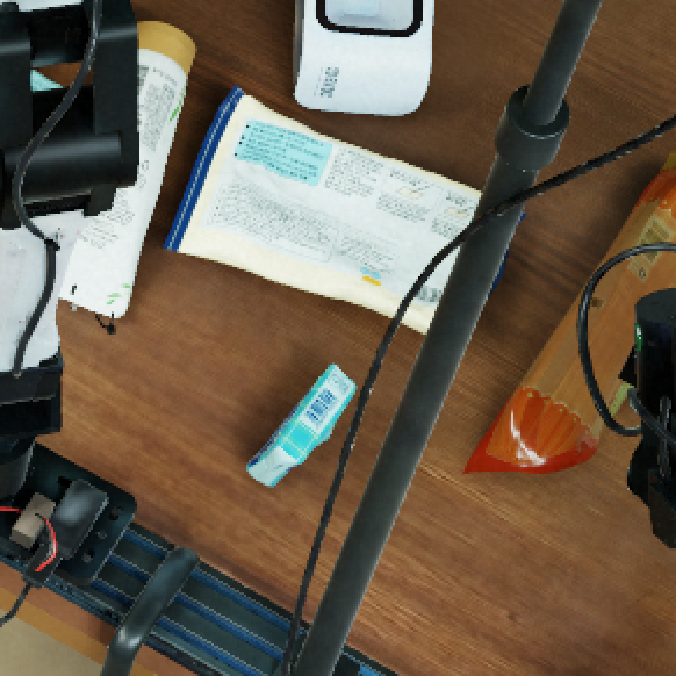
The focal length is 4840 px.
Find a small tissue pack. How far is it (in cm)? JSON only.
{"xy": [291, 435], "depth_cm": 308.6}
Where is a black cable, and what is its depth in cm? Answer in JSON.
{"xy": [370, 379], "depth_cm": 268.5}
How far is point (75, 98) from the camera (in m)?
2.727
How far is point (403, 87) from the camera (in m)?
3.271
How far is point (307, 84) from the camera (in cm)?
326.2
